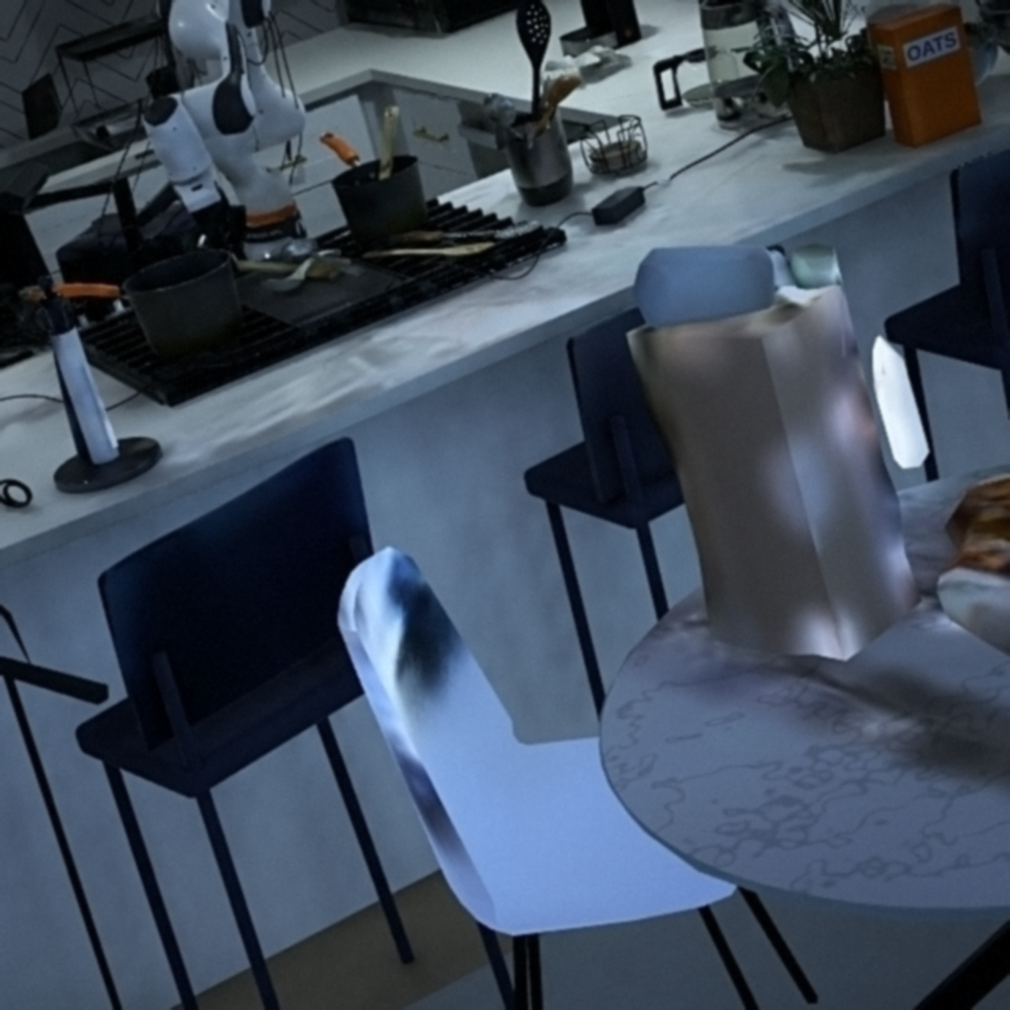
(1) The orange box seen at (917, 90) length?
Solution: 0.22 metres.
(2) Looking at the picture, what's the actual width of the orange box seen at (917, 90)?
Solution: 0.16 metres.
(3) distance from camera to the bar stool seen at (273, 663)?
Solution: 3.41 metres.
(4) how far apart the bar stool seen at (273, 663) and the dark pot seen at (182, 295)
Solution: 0.89 metres.
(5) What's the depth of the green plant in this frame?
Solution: 4.30 metres.
